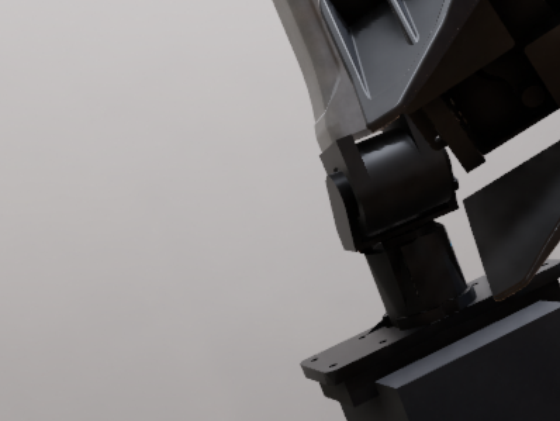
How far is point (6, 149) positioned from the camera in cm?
120.6

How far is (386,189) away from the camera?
689mm

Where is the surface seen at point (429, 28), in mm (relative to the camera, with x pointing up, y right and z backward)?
(58, 48, -330)

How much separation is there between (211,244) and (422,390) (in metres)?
0.63

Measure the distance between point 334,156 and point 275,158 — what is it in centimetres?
59.4

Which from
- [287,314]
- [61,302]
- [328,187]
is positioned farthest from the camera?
[287,314]

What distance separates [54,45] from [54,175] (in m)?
0.15

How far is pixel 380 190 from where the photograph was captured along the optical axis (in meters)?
0.69

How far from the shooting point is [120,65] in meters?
1.25

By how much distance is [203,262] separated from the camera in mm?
1268

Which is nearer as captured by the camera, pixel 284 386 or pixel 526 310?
pixel 526 310

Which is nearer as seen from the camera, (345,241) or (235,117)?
(345,241)

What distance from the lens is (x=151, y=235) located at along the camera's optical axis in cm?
125.1

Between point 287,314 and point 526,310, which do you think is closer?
point 526,310

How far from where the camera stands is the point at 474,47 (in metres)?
0.38

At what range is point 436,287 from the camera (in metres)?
0.72

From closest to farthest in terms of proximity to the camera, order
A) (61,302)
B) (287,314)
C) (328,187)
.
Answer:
1. (328,187)
2. (61,302)
3. (287,314)

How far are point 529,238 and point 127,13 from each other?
97.0 centimetres

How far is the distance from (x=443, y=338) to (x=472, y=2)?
41.9 cm

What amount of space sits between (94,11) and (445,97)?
904 millimetres

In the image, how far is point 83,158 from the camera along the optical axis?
4.039ft

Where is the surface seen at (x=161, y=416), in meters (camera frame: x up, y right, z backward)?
(-0.248, -0.144, -1.246)

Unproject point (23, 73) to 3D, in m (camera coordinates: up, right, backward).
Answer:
(0.158, -0.297, -1.215)
